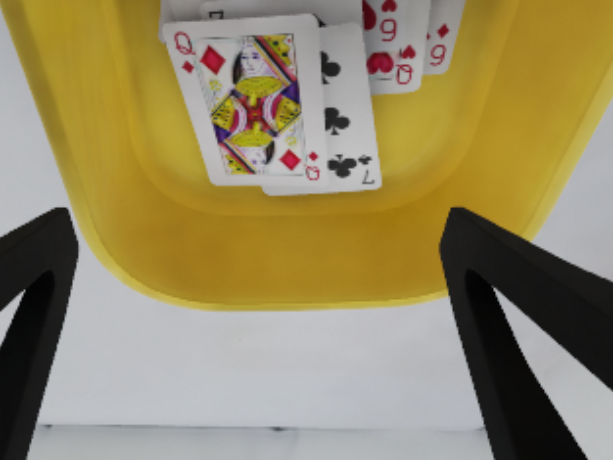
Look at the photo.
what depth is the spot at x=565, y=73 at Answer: Depth: 14.7 cm.
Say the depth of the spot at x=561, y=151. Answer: Maybe 15.5 cm.
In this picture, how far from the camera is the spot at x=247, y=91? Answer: About 17.6 cm.
